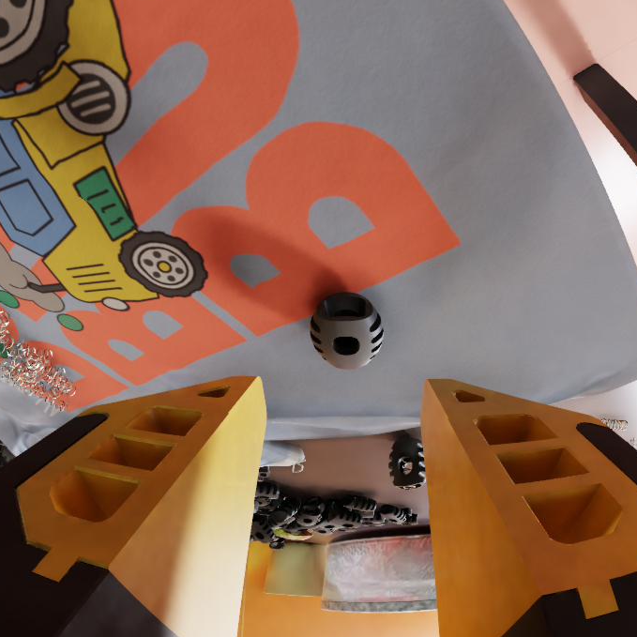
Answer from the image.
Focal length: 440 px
**Question:** please estimate depth for the spot at pixel [432, 77]
(in cm)
**Answer:** 5.7

**Question:** Give the depth of the dark housing at [356, 349] relative to the camera. (in cm)
**Answer:** 10.1

**Question:** What's the range from the camera to the spot at pixel [3, 292] in cm?
**Answer:** 11.0

**Question:** How far from the camera would you say the spot at pixel [468, 235] is in cm?
**Answer:** 8.3

**Question:** Depth of the spot at pixel [498, 530] from the viewer in cm?
**Answer:** 4.4

**Question:** What's the camera's distance to the spot at pixel [248, 51] in cm?
**Answer:** 5.5

